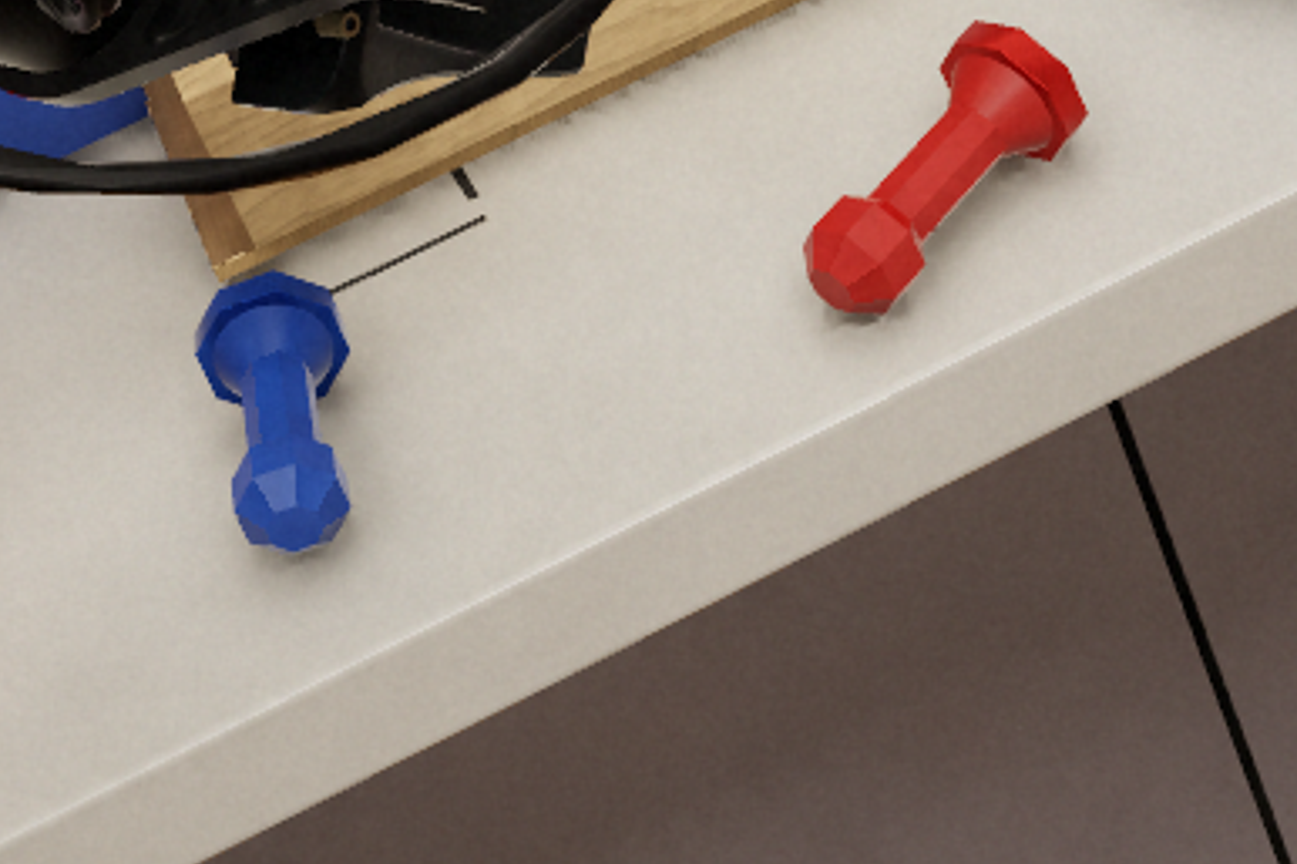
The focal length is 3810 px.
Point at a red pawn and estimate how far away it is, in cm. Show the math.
Pixel: (1026, 102)
Edges: (813, 290), (1049, 54)
Span in pixels = √((1049 - 813)² + (290 - 54)²) = 334 px
Physical span ≈ 6.4 cm
Depth = focal length × physical span / span in pixels = 3810 × 6.4 / 334 = 73.0 cm
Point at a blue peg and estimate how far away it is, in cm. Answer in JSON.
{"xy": [267, 354], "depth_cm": 73.0}
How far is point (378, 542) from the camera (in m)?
0.70
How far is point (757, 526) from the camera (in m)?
0.69
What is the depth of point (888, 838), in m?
1.49
